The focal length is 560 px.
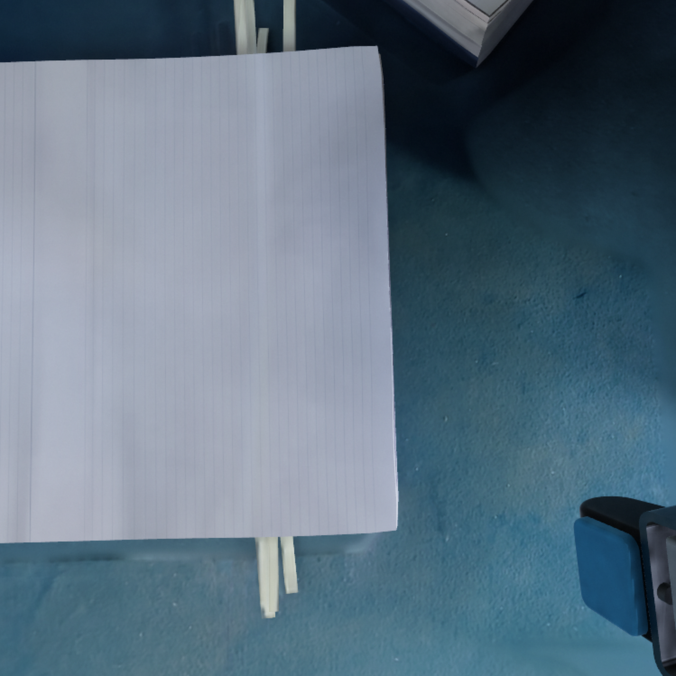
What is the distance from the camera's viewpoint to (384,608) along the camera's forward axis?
1.762 ft

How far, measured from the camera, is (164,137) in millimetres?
474

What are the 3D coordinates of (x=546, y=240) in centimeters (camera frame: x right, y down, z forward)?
(20.7, -9.7, 56.0)

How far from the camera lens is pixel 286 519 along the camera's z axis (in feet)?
1.482

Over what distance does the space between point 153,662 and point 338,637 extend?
0.177m

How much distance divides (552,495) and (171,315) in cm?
39.2

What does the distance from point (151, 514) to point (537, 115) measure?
522mm

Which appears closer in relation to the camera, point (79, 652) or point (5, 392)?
point (5, 392)

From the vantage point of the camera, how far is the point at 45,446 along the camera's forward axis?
1.505 ft

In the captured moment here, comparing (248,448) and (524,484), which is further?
(524,484)

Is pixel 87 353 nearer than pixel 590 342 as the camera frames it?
Yes

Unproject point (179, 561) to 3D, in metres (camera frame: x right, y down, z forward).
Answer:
(-0.153, 0.216, 0.542)

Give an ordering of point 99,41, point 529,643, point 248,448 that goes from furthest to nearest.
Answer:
1. point 99,41
2. point 529,643
3. point 248,448

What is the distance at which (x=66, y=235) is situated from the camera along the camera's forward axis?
47.0 centimetres

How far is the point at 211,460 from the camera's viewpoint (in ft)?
1.491

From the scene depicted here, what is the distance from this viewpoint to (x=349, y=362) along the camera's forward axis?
18.08 inches

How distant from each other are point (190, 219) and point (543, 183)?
1.138 feet

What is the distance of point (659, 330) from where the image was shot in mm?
553

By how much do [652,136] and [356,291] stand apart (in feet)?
1.172

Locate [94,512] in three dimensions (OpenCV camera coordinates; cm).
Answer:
(-19.7, 14.1, 45.4)

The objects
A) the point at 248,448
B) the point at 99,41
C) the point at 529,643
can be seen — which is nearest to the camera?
the point at 248,448

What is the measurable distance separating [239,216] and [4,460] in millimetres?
278

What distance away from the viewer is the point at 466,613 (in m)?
0.536
